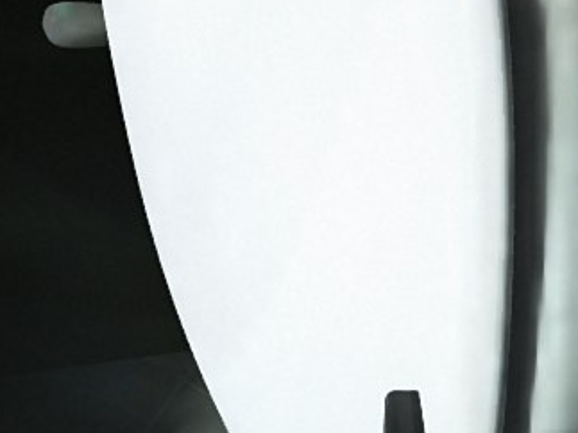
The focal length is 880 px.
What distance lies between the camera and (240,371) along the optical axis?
0.342 metres

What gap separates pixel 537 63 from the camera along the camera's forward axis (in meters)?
0.195

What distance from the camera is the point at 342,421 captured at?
253 mm

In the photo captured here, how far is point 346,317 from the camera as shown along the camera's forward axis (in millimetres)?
245

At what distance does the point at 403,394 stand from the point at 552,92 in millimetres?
79

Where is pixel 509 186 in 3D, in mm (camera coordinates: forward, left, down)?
(189, -48, -6)

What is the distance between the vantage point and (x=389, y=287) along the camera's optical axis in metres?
0.222

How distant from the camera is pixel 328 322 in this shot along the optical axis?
0.257 meters

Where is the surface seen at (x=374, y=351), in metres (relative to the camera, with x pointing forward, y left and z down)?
(0.232, -0.023, 0.036)

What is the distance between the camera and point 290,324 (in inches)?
11.18

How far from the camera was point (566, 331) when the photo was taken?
7.68 inches

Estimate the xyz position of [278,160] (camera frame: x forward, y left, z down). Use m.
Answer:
(0.282, 0.003, -0.017)

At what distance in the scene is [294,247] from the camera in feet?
0.904
